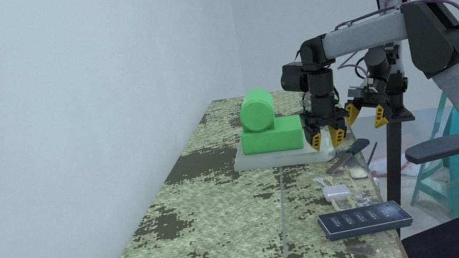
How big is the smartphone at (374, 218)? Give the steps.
True size: about 17.6 cm
Edges: (322, 228), (407, 212)
Apparent size = sqrt((407 - 322)^2 + (228 - 212)^2) = 86 px
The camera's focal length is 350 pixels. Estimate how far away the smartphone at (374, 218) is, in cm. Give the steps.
Depth = focal length * true size / apparent size = 350 * 17.6 / 86 = 71.6 cm
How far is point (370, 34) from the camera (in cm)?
69.2
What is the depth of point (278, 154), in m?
1.100
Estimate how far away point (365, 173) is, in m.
0.941
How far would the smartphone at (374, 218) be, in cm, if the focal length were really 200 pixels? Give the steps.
Depth = focal length * true size / apparent size = 200 * 17.6 / 86 = 40.9 cm
